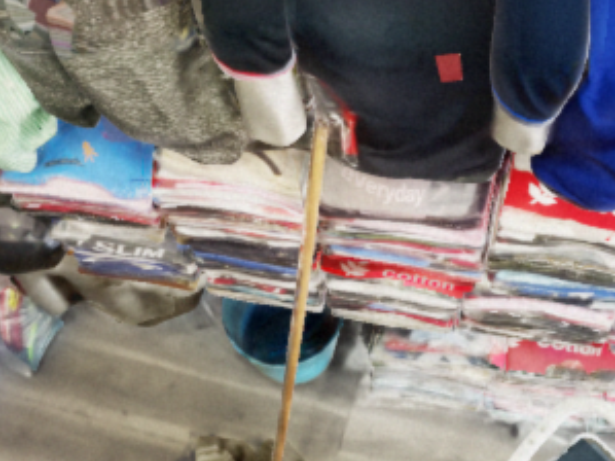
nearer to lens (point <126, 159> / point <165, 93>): point <165, 93>
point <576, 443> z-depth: 1.67 meters
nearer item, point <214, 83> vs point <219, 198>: point <214, 83>
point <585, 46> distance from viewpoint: 1.12 meters
